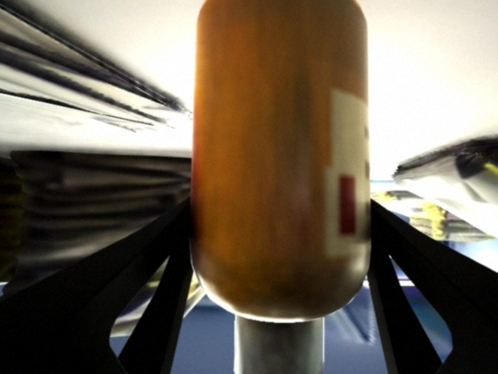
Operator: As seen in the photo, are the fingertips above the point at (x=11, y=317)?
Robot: Yes.
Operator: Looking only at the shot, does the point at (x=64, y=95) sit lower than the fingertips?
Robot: No.
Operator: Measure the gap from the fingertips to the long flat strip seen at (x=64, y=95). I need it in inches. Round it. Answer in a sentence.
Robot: The straight-line distance between the gripper tips and the long flat strip seen at (x=64, y=95) is 9 inches.
